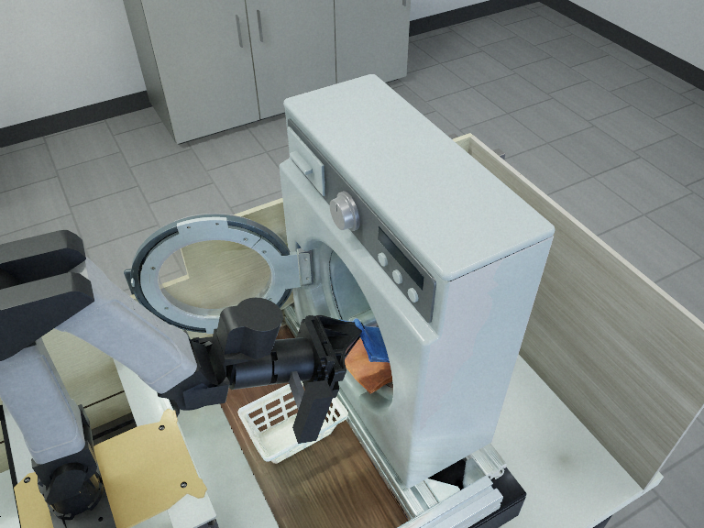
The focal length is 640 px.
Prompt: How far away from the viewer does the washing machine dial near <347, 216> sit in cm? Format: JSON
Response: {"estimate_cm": 75}

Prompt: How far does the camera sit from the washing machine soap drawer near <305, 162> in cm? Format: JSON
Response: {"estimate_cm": 83}

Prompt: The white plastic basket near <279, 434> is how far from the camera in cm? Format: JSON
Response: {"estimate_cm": 103}

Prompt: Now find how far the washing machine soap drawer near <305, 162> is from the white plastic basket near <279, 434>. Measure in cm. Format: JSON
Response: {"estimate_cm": 46}

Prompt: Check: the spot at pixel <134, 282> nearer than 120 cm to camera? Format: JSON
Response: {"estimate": true}

